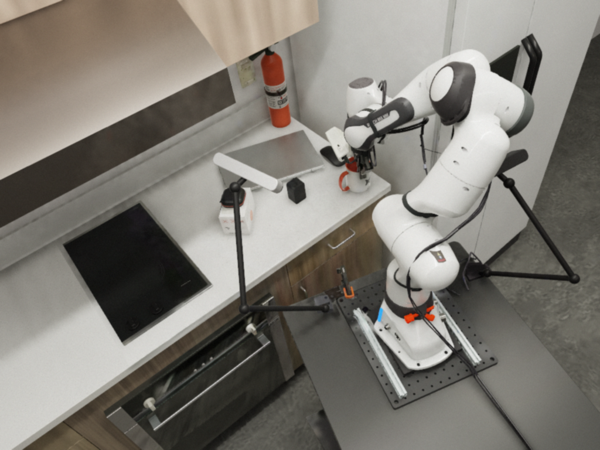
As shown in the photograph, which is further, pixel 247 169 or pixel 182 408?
pixel 182 408

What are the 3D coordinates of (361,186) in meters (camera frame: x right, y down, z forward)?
(0.206, -0.129, 1.638)

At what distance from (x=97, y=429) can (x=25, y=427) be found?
225 mm

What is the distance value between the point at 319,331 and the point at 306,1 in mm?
938

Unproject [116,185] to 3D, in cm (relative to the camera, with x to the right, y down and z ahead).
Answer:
(-64.5, -13.9, 171.6)

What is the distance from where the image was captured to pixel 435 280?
996 mm

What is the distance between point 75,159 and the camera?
93.7 cm

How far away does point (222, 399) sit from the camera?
1.75m

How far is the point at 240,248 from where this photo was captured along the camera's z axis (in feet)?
3.61

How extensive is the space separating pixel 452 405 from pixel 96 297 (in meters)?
1.06

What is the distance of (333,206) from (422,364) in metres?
0.61

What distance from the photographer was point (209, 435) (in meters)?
1.84

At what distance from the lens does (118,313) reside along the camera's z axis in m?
1.43

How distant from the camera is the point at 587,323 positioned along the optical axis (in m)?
2.19

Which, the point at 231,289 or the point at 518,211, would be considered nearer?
the point at 231,289

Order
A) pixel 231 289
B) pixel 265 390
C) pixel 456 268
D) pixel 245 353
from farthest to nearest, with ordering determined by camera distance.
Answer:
pixel 265 390 > pixel 245 353 > pixel 231 289 > pixel 456 268

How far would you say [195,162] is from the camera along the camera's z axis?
6.120 feet
